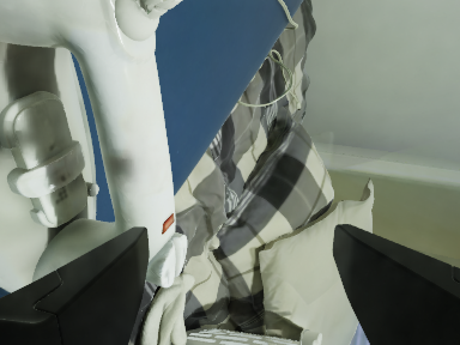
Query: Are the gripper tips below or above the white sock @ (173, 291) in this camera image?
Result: Above
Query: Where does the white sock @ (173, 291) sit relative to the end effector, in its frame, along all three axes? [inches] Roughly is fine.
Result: left: 3, down: 11, forward: 13
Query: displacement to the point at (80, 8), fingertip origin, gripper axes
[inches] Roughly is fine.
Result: left: 2, up: 3, forward: 1
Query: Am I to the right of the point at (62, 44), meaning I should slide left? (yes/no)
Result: Yes
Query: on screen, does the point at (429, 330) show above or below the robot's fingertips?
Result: Below
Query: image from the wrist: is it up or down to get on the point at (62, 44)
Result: up
